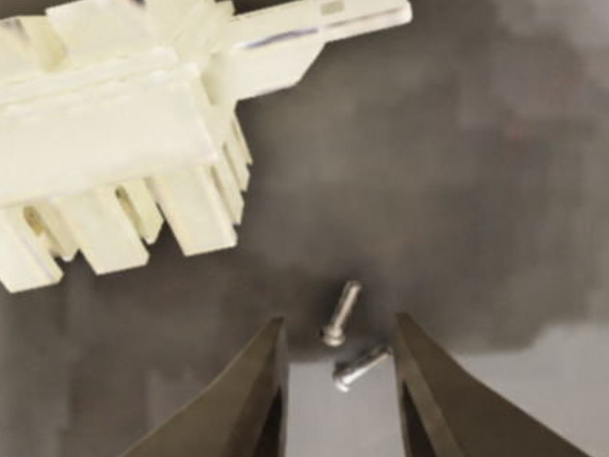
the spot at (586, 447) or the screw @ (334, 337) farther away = The spot at (586, 447).
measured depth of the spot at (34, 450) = 152 mm.
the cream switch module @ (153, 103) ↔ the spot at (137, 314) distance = 73 mm.
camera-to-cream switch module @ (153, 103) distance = 66 mm.
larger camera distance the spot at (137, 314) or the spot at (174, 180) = The spot at (137, 314).
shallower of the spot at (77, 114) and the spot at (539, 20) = The spot at (77, 114).
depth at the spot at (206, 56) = 66 mm.
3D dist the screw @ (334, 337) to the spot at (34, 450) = 96 mm.
